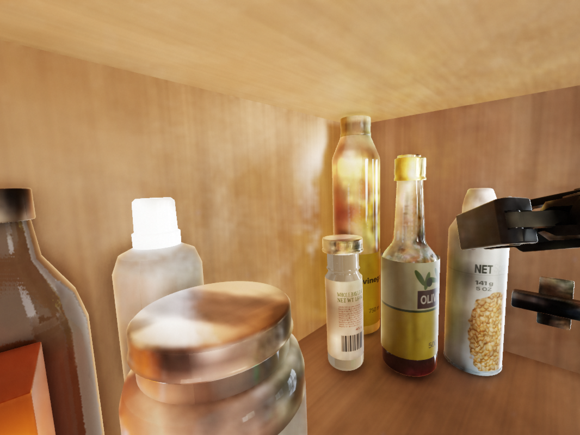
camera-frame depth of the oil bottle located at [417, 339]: 27.9cm.
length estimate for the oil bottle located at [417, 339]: 19.7cm.
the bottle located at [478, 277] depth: 27.8cm.
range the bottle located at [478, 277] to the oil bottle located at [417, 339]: 8.6cm.
